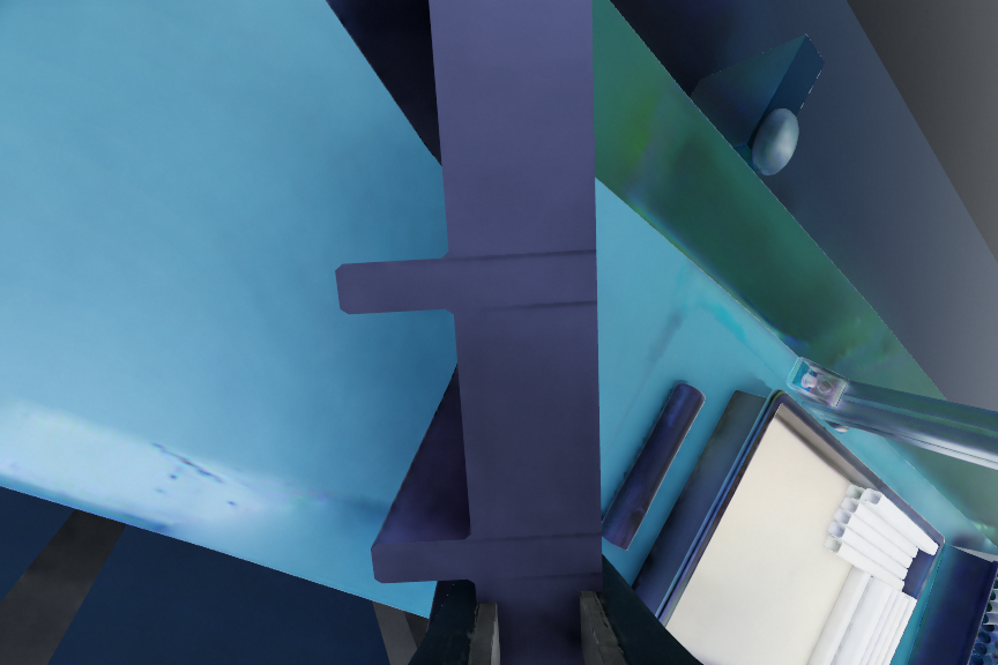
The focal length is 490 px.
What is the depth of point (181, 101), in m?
0.313
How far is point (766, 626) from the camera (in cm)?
61.1
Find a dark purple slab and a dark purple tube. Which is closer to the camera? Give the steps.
Dark purple slab: pixel (484, 475), depth ≈ 6.5 cm
Dark purple tube: pixel (656, 457), depth ≈ 49.3 cm
Compare the depths: 6.5 < 49.3
Closer to the camera: dark purple slab
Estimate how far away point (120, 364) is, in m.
0.317
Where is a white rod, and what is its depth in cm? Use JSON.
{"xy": [844, 610], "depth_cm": 65.6}
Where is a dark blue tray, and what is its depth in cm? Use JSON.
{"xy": [701, 513], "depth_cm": 51.7}
